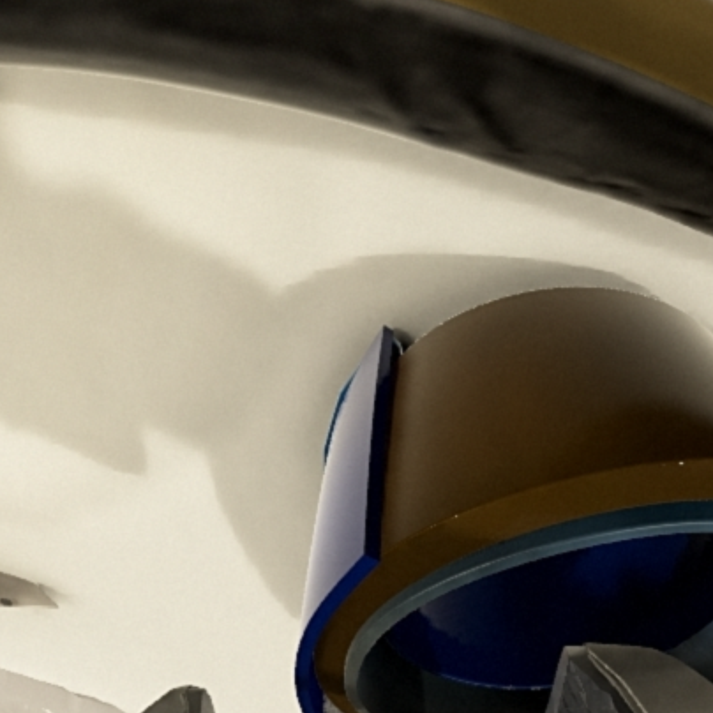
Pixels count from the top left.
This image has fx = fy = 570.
**depth from camera for the brown tape roll at (x=523, y=417)
(A) 3.4 centimetres
(B) 6.8 centimetres**
B

**The brown tape roll at (x=523, y=417) from pixel (x=410, y=426), distance in cm?**
1.9 centimetres

**Given pixel (x=410, y=426) and pixel (x=650, y=200), return the one farther from the camera.
(A) pixel (x=650, y=200)
(B) pixel (x=410, y=426)**
B

**What's the depth of pixel (x=510, y=417) in this frame?
(A) 6.9 centimetres
(B) 11.1 centimetres**
A

**Pixel (x=27, y=285) farther than pixel (x=636, y=406) by?
(A) 4.9 centimetres
(B) 2.6 centimetres**
A

**Figure out whether pixel (x=431, y=436) or pixel (x=281, y=472) is nearer the camera.
(A) pixel (x=281, y=472)
(B) pixel (x=431, y=436)**
B

**What distance separates pixel (x=431, y=436) from pixel (x=27, y=285)?
(A) 9.5 centimetres
(B) 19.8 centimetres**
A

**Tell me the distance between pixel (x=510, y=417) and pixel (x=650, y=200).
(A) 4.7 centimetres
(B) 6.9 centimetres
(C) 3.1 centimetres
(D) 10.3 centimetres**
C

